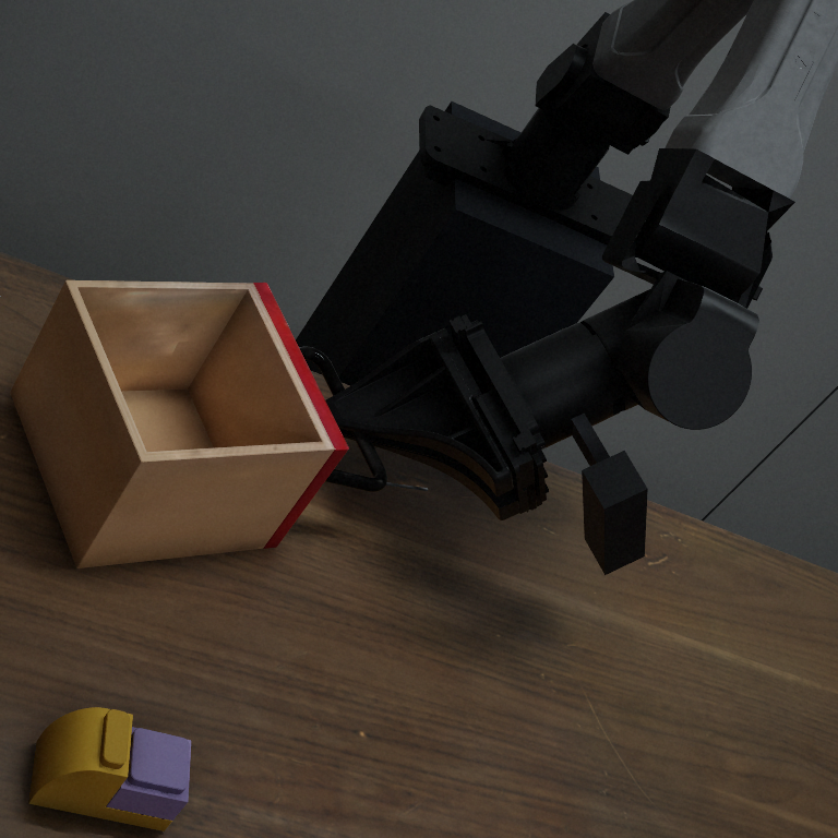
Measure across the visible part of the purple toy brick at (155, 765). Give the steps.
Physical span: about 3.6 cm
Endpoints: (144, 815), (163, 733)
Apparent span = sqrt((163 - 144)^2 + (815 - 733)^2) = 84 px
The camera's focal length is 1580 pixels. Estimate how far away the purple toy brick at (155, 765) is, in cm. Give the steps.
Distance from the camera = focal length * physical span / apparent span = 1580 * 3.6 / 84 = 67.7 cm
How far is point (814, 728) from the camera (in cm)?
98.7
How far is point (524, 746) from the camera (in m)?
0.858
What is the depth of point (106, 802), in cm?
69.5
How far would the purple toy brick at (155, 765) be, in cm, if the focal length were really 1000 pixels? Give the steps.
Distance from the camera = focal length * physical span / apparent span = 1000 * 3.6 / 84 = 42.9 cm
